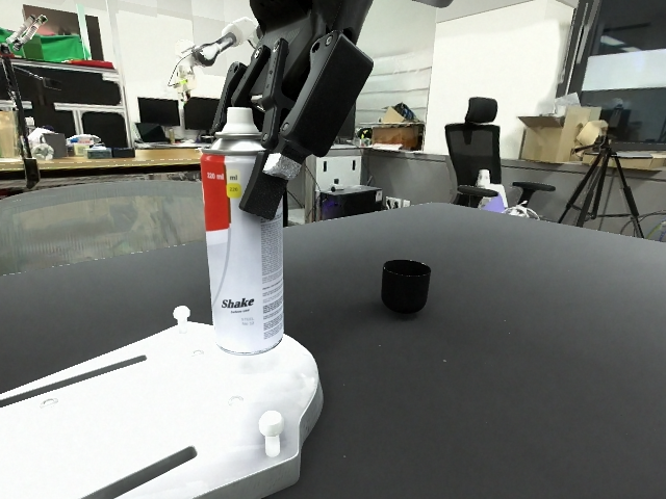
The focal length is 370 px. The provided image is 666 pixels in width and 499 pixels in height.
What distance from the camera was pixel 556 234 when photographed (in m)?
0.789

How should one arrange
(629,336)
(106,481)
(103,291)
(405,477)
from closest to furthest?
(106,481) → (405,477) → (629,336) → (103,291)

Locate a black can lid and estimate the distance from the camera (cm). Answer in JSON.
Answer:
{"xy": [398, 290], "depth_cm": 39.9}

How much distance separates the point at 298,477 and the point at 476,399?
0.154m

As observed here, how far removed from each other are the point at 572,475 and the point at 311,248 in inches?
18.40

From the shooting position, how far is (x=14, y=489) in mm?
179

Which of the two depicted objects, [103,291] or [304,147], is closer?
[304,147]

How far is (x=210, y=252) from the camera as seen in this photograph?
0.240 metres

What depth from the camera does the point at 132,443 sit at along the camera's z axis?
0.210 meters

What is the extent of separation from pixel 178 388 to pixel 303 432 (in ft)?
0.310

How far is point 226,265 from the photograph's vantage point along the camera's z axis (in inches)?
9.25

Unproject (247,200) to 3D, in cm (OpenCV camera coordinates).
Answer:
(-5.1, -2.9, 21.3)

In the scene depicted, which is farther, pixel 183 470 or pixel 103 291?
pixel 103 291

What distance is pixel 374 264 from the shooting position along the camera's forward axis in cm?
57.6

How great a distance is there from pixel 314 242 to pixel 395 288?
299 mm

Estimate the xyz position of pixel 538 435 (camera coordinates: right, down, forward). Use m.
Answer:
(0.141, 0.128, 0.263)

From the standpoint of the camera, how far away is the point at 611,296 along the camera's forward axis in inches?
19.46

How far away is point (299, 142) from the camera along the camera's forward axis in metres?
0.196
